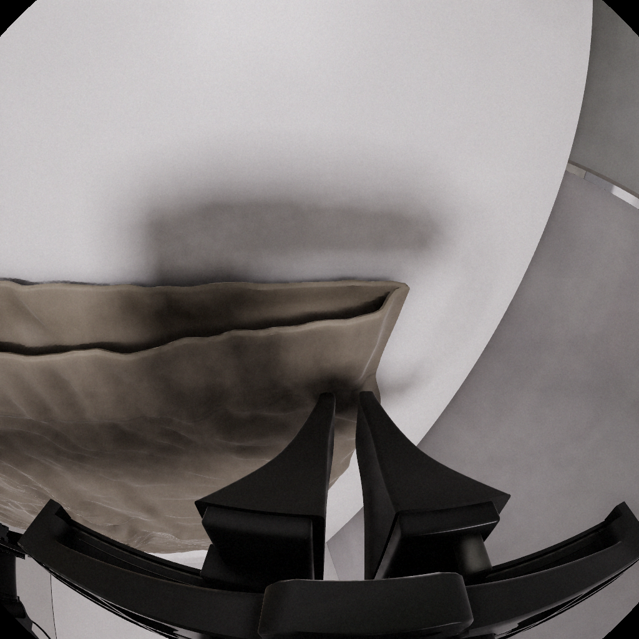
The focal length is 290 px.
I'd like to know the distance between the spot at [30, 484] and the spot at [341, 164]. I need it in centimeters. 26.2 centimeters
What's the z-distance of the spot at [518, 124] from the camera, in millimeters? 70 millimeters
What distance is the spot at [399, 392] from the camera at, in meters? 0.152 meters
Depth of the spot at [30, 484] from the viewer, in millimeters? 109 millimeters
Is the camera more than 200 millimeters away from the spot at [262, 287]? No
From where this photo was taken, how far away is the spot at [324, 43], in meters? 0.047 meters
